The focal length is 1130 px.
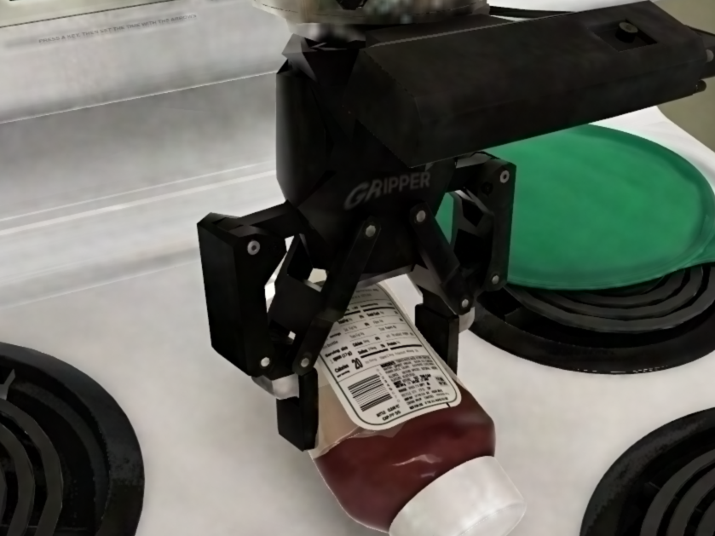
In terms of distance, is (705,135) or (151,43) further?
(705,135)

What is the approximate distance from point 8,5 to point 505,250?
28.6cm

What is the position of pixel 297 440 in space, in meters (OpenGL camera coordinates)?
(-0.024, -0.070, -0.463)

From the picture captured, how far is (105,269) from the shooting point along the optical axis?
676 mm

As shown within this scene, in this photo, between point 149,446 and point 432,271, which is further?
point 149,446

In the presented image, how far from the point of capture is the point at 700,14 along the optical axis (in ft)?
3.217

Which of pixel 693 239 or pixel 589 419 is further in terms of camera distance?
pixel 693 239

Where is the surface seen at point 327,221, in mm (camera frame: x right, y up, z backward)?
(-11, 17, -431)

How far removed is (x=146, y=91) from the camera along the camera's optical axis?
0.618 metres

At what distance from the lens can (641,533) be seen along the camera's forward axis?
50.6 centimetres

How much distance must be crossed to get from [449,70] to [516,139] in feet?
0.110

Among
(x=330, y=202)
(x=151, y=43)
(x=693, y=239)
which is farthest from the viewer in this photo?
(x=693, y=239)

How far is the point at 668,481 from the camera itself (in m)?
0.530

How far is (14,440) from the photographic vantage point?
1.812ft

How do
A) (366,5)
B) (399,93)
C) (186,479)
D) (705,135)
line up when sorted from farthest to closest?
(705,135) → (186,479) → (366,5) → (399,93)

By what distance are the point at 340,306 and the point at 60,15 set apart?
257 millimetres

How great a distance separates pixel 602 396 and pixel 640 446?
4.2cm

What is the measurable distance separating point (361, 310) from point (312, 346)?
5.2 centimetres

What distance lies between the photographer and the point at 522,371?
0.607 meters

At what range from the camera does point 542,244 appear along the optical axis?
2.220 ft

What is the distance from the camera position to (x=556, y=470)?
1.799ft

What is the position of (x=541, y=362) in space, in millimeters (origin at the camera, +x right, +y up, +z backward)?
(100, -51, -611)

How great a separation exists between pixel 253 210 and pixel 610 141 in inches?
9.82
